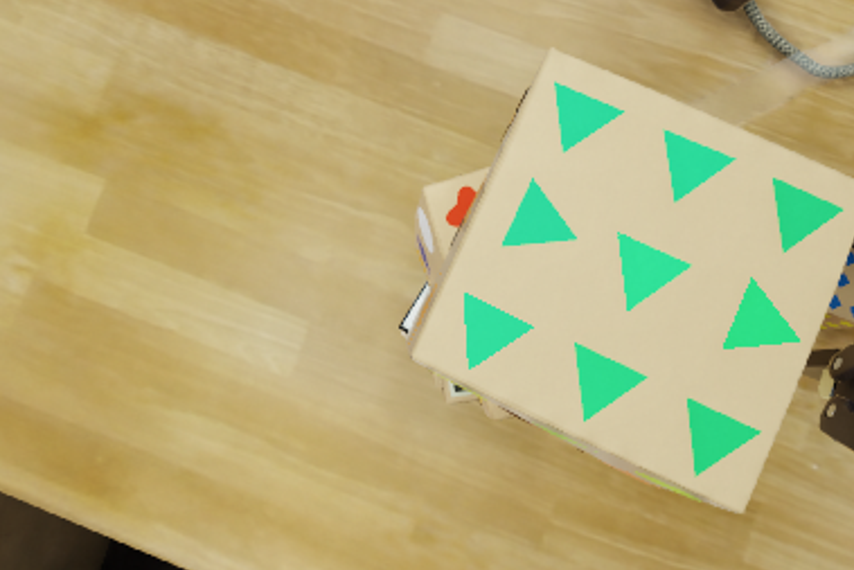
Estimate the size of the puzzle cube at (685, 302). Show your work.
Real span ≈ 5.6 cm
Edges: (469, 207), (808, 356)
Span in the image = √((808 - 469)² + (356 - 207)²) = 370 px
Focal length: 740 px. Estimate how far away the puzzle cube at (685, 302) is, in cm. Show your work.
Distance = focal length · real span / span in the image = 740 · 5.6 / 370 = 11.2 cm
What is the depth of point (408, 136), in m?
0.35
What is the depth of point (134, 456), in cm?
33.4
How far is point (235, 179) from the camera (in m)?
0.35
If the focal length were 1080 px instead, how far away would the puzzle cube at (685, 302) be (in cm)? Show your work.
Distance = focal length · real span / span in the image = 1080 · 5.6 / 370 = 16.3 cm
